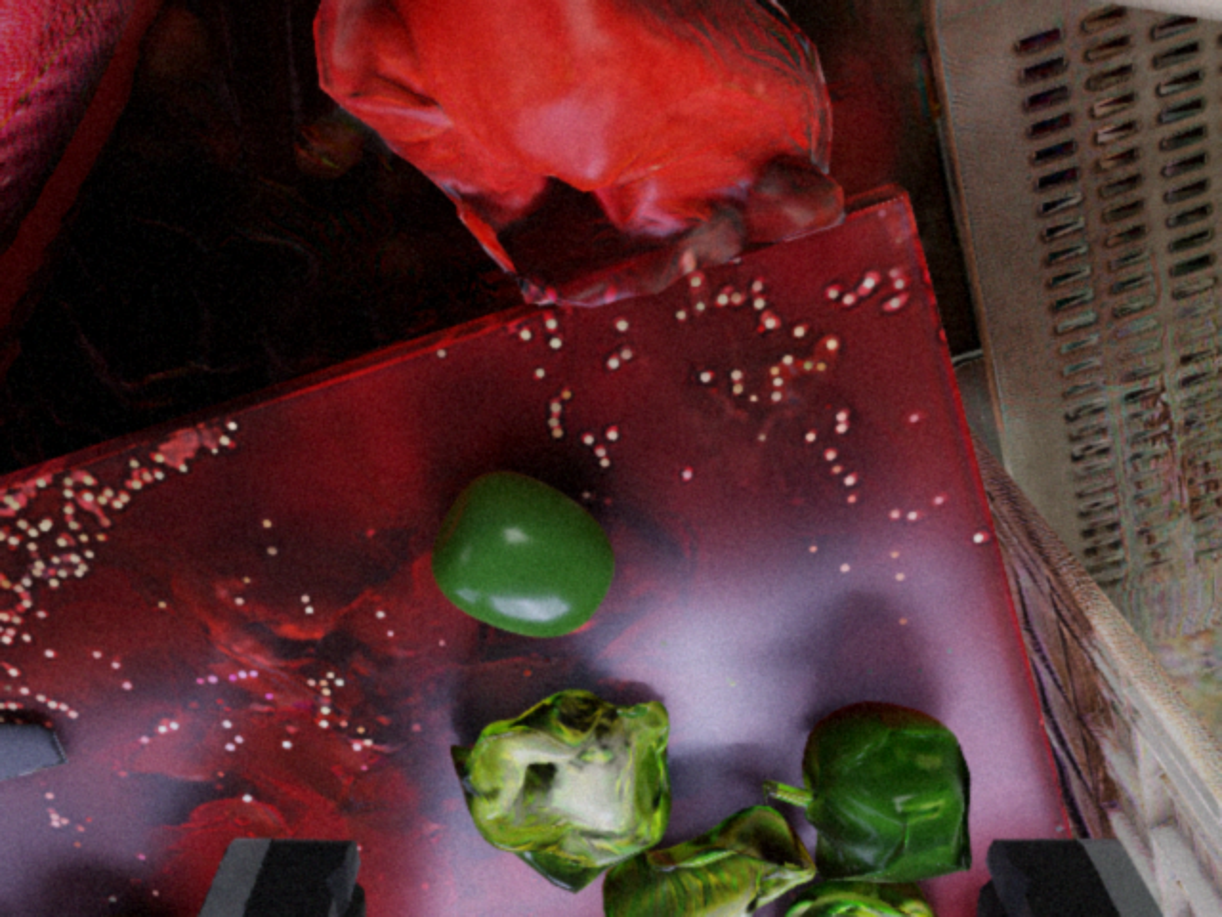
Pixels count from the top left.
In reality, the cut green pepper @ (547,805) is ninety-five millimetres wide.
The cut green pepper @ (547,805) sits four hundred eighty-one millimetres from the camera.
